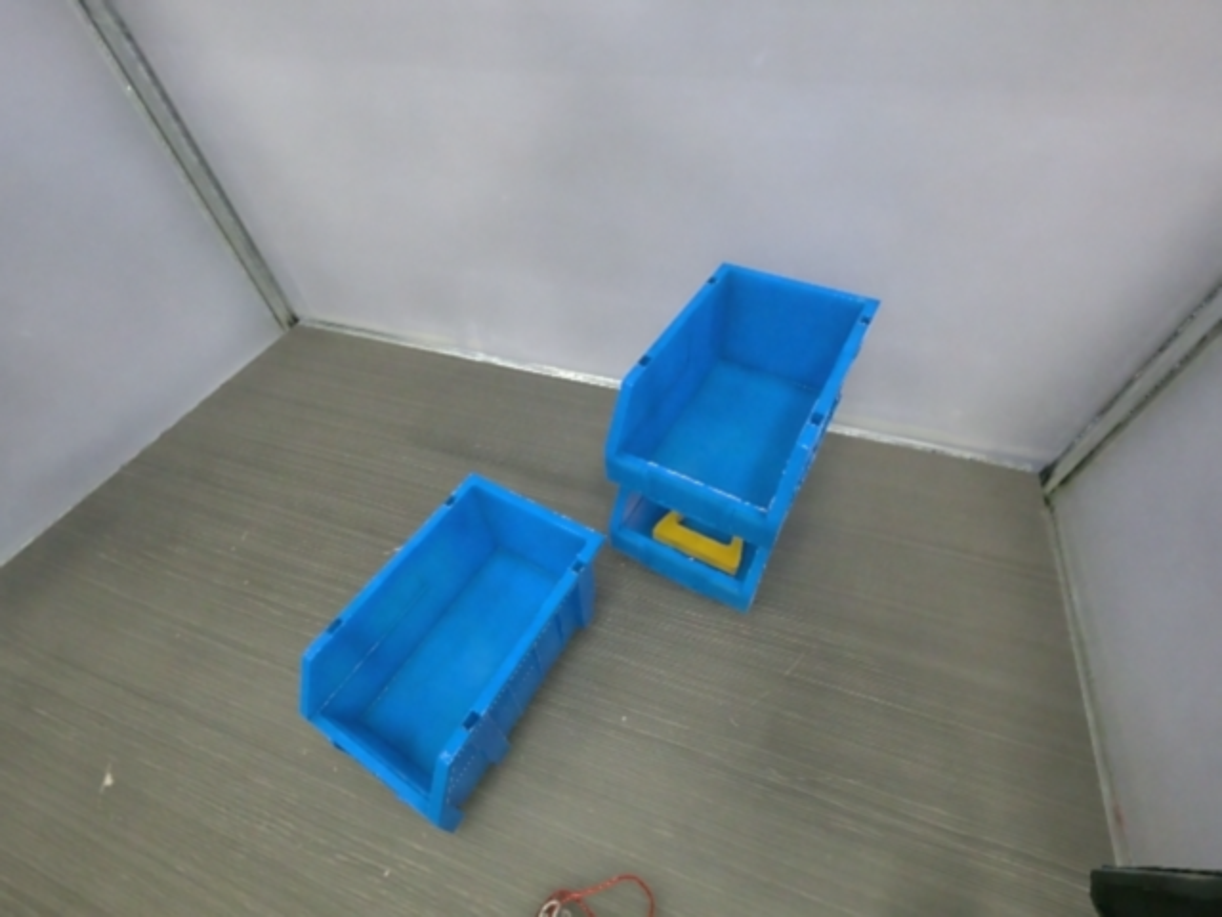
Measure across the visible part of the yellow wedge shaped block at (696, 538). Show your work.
Real size ≈ 9.3 cm
Edge pixels: (659, 522), (740, 558)
Apparent size = √((740 - 659)² + (558 - 522)²) = 89 px
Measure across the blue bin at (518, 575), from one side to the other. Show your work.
Real size ≈ 17.3 cm
Edge pixels: (370, 581), (536, 691)
Apparent size = √((536 - 370)² + (691 - 581)²) = 199 px
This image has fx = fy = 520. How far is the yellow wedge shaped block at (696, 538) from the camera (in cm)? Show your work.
Depth = focal length · real size / apparent size = 520 · 9.3 / 89 = 54.3 cm
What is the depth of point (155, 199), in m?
0.73
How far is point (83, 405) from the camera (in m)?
0.71
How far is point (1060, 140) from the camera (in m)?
0.43
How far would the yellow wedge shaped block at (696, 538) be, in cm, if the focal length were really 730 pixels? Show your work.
Depth = focal length · real size / apparent size = 730 · 9.3 / 89 = 76.3 cm
